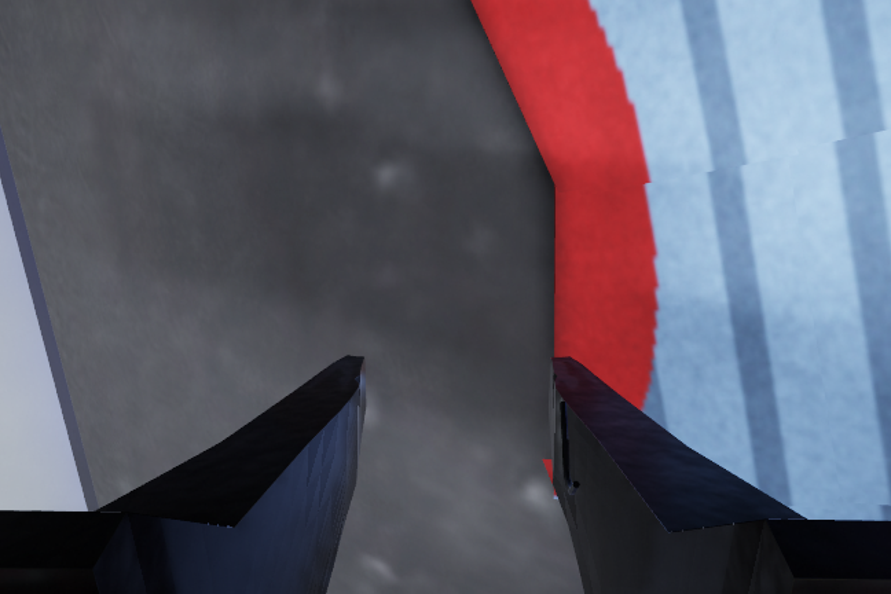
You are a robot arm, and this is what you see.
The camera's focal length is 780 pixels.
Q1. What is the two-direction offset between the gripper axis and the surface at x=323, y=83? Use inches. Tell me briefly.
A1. You'd move 1.6 in to the left and 1.3 in up.

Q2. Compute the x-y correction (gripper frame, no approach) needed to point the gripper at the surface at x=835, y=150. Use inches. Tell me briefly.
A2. Go 2.9 in to the right and 1.4 in up.

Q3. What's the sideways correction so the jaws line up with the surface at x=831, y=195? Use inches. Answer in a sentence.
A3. The horizontal offset in the image from the tool tip to the surface at x=831, y=195 is 2.9 in to the right.

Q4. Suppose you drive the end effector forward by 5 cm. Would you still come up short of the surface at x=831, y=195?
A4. No

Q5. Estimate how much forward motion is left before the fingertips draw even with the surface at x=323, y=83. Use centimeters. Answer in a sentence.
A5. Only counting the approach direction, the surface at x=323, y=83 is forward of the fingertip plane by 11.3 cm.

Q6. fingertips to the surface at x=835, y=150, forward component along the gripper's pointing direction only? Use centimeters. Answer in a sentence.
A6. For the fingertips to be even with the surface at x=835, y=150, the arm must advance 3.3 cm.

